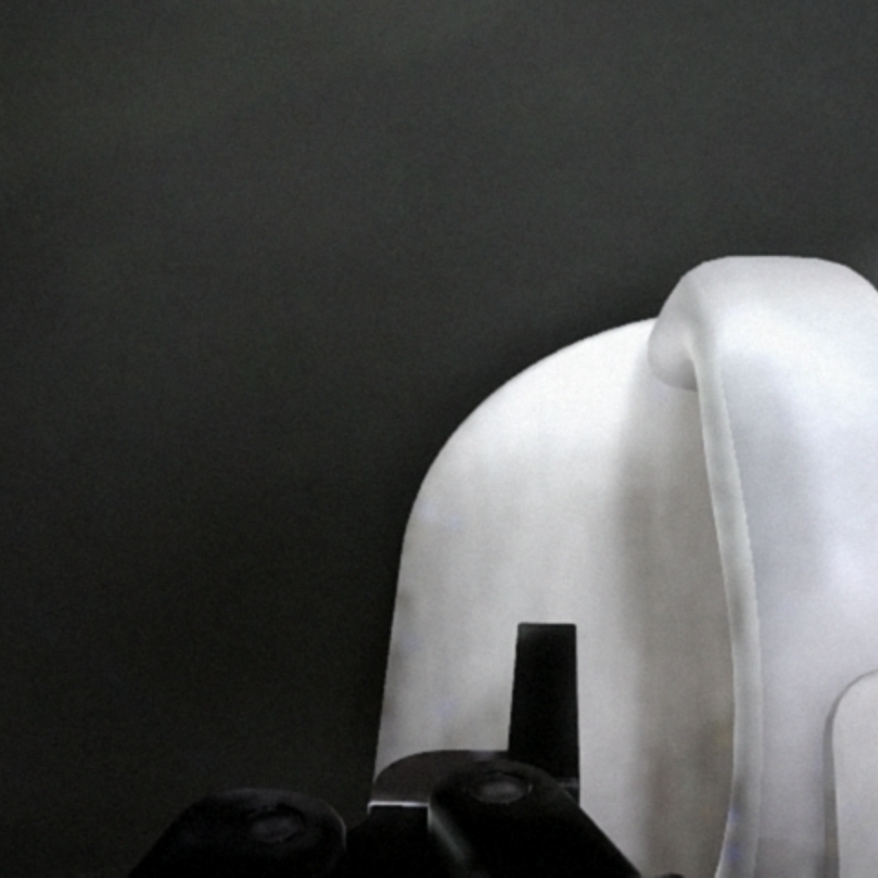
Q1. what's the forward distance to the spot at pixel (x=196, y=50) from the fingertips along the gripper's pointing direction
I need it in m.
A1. Only counting the approach direction, the spot at pixel (x=196, y=50) is forward of the fingertip plane by 0.084 m.

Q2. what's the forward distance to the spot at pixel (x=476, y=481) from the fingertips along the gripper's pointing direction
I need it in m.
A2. Only counting the approach direction, the spot at pixel (x=476, y=481) is forward of the fingertip plane by 0.078 m.

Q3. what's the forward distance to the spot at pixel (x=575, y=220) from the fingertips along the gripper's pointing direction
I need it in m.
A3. Only counting the approach direction, the spot at pixel (x=575, y=220) is forward of the fingertip plane by 0.094 m.

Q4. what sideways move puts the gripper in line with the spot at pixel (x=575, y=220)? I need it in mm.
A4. Compared with the fingertips, the spot at pixel (x=575, y=220) sits off to the side by 30 mm to the left.

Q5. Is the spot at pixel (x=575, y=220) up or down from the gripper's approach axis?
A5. In the end effector's frame, pointing straight at the spot at pixel (x=575, y=220) requires the gripper to move up.

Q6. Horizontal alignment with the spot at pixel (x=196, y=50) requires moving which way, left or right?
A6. To bring the tool in line with the spot at pixel (x=196, y=50), nudge it left.

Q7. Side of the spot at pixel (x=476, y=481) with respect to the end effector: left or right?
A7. With respect to the fingers, the spot at pixel (x=476, y=481) is located on the left.

